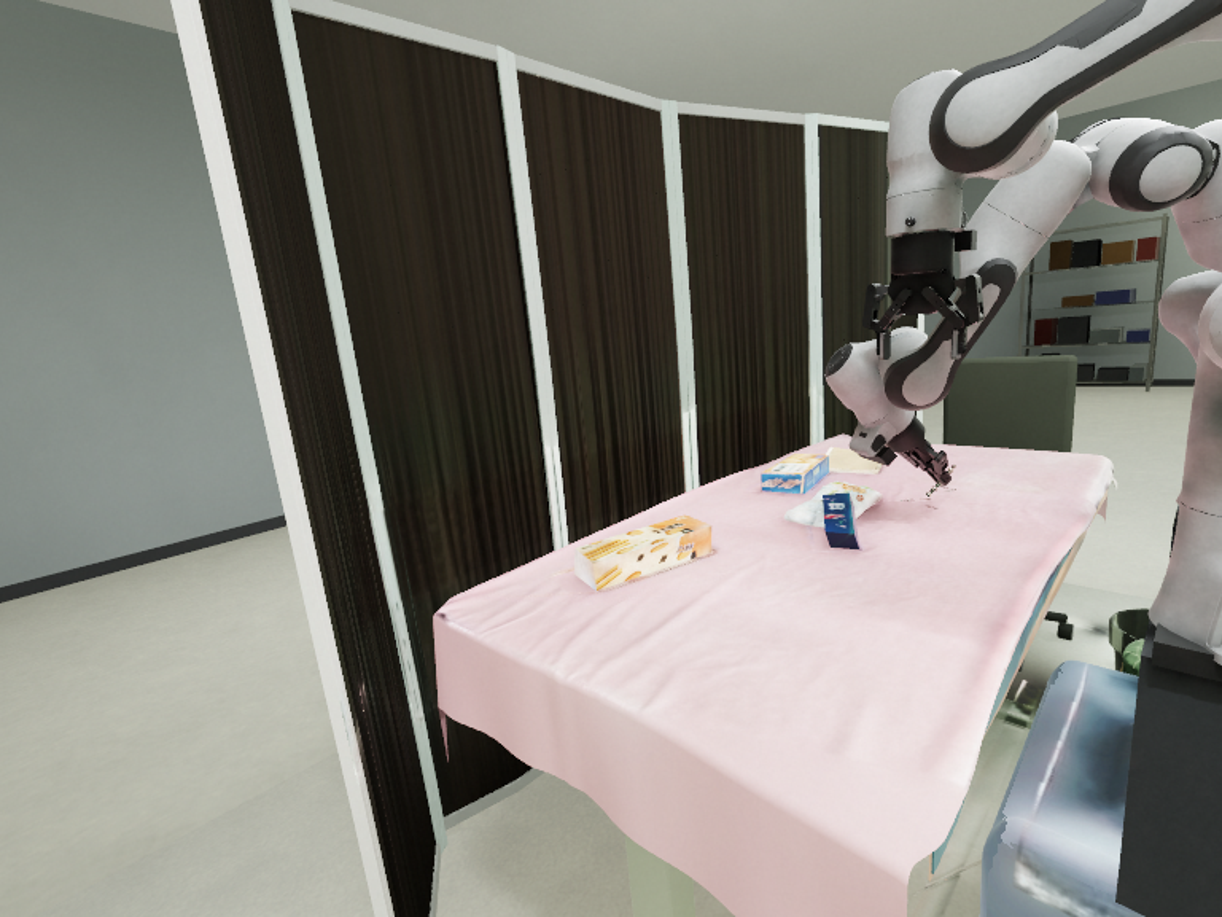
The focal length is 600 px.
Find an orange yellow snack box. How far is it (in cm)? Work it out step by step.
Pixel: (659, 548)
Edge pixels: (574, 572), (710, 530)
Apparent size = sqrt((710 - 574)^2 + (572 - 530)^2) = 142 px
Real size ≈ 24.4 cm
Depth = focal length * real size / apparent size = 600 * 24.4 / 142 = 103.1 cm
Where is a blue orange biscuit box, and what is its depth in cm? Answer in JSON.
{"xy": [796, 472], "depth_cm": 135.3}
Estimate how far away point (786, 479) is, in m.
1.349
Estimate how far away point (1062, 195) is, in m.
0.843
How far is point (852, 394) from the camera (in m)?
1.067
